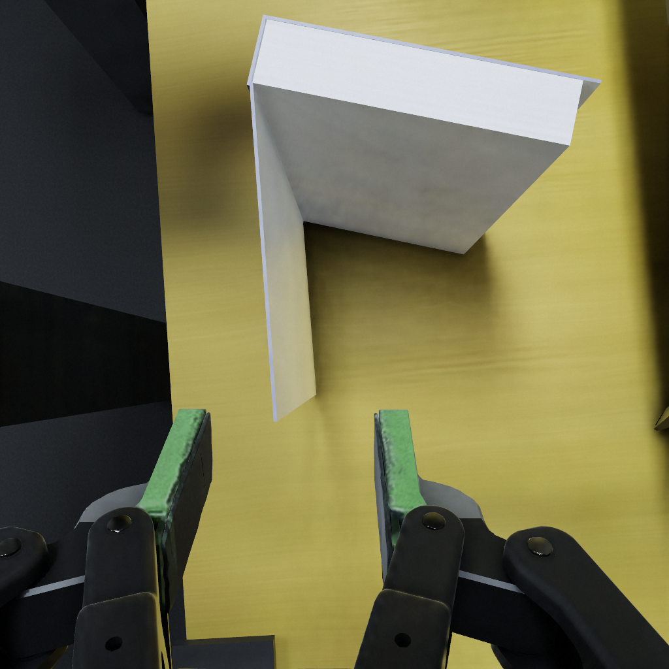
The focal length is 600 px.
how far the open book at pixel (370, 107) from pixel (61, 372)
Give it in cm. ~53.9 cm
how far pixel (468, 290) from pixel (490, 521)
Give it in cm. ~19.9 cm
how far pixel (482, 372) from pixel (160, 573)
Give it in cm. ~43.8 cm
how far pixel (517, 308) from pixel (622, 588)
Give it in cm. ~25.2 cm
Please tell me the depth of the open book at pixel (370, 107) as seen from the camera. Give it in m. ~0.274 m
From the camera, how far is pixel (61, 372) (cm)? ~68.0 cm
